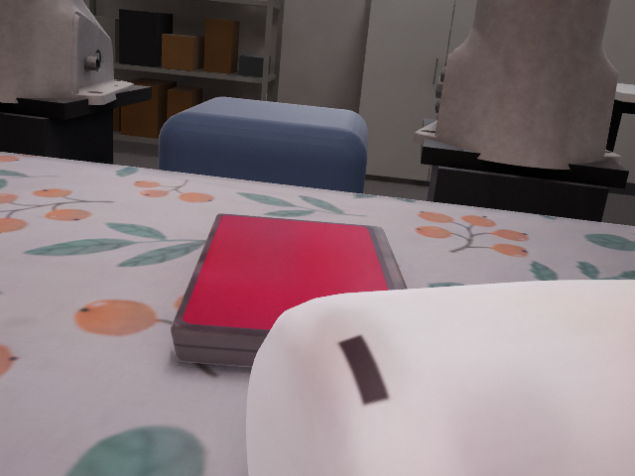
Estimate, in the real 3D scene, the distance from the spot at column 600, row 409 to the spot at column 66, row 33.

0.630 m

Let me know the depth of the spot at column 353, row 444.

0.087 m

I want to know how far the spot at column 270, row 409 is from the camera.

0.118 m

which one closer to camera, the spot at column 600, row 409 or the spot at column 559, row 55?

the spot at column 600, row 409

